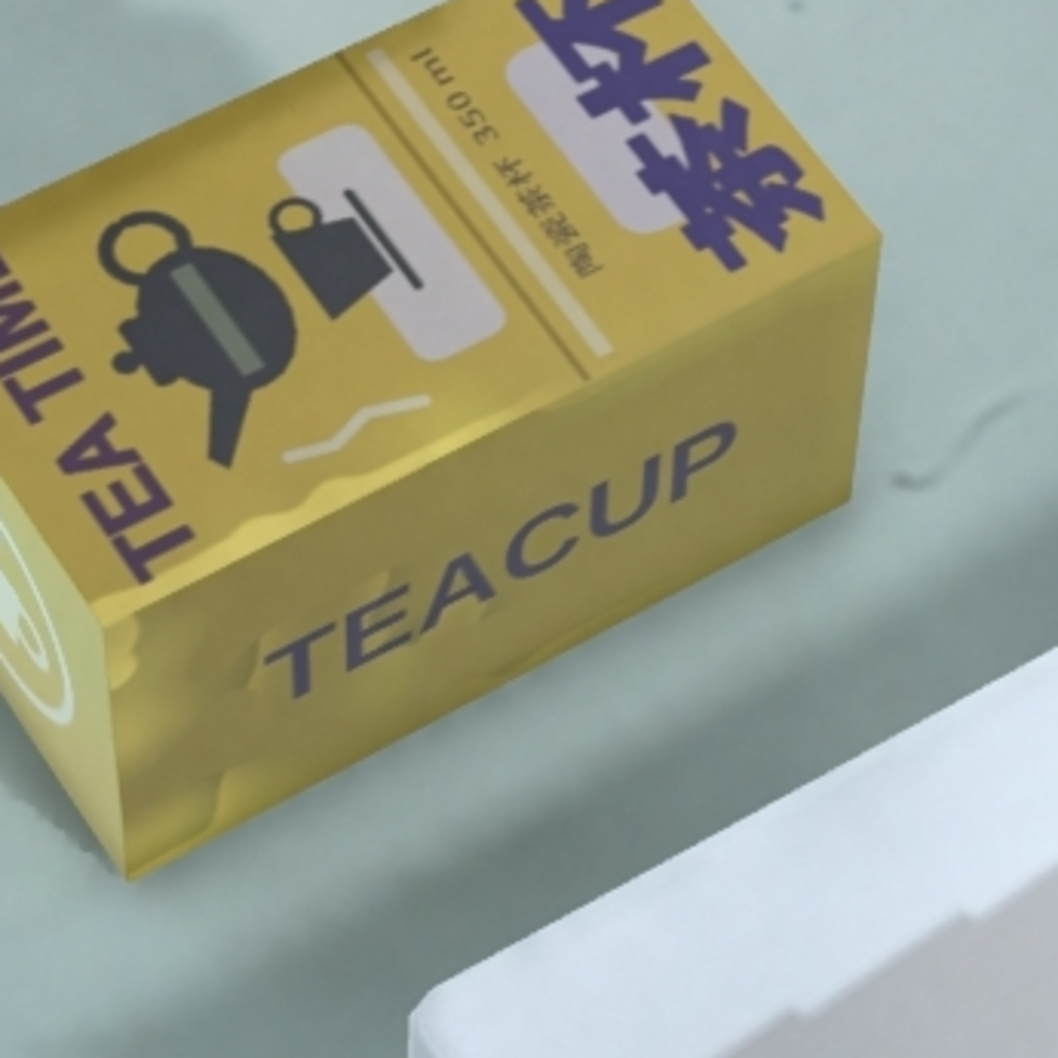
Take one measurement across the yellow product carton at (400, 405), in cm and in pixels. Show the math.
True size ≈ 12.2 cm
Edges: (238, 98), (538, 665)
Size in the image = √((538 - 238)² + (665 - 98)²) = 641 px
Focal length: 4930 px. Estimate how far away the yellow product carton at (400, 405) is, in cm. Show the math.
Distance = focal length × true size / size in the image = 4930 × 12.2 / 641 = 93.8 cm
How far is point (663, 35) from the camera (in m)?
0.918
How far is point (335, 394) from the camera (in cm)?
86.2
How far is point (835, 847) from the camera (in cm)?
43.9
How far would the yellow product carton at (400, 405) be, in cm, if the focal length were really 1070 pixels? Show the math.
Distance = focal length × true size / size in the image = 1070 × 12.2 / 641 = 20.4 cm
